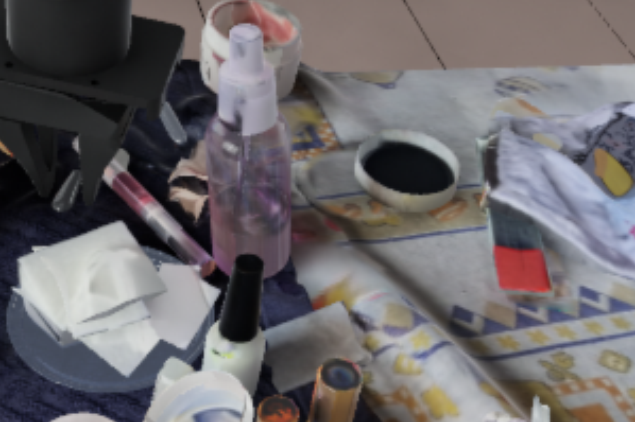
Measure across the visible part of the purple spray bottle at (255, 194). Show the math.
Physical size ≈ 4.1 cm
Opposite edges: (208, 194), (290, 194)
Size in the image = 290 - 208 = 82 px
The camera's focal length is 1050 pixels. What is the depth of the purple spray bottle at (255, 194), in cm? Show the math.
Depth = focal length * physical size / size in the image = 1050 * 4.1 / 82 = 52.5 cm
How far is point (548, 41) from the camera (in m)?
2.25
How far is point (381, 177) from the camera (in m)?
0.64
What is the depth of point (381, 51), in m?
2.12
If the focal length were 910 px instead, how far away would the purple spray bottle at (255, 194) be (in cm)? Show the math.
Depth = focal length * physical size / size in the image = 910 * 4.1 / 82 = 45.5 cm
